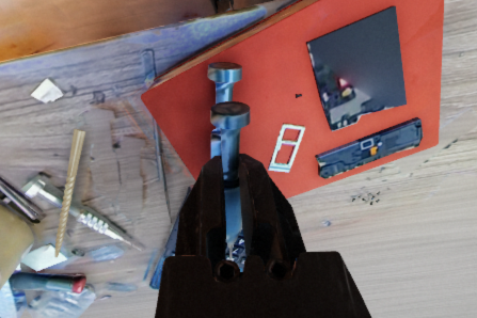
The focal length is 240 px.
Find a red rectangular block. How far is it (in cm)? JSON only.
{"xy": [277, 72], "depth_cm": 13.1}
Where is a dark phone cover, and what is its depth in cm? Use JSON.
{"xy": [371, 75], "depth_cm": 13.1}
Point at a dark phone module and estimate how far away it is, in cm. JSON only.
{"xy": [406, 140], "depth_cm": 15.3}
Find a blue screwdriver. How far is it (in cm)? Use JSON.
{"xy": [223, 78], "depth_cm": 11.5}
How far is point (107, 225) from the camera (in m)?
0.240
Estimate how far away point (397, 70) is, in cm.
13.0
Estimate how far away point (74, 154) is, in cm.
19.3
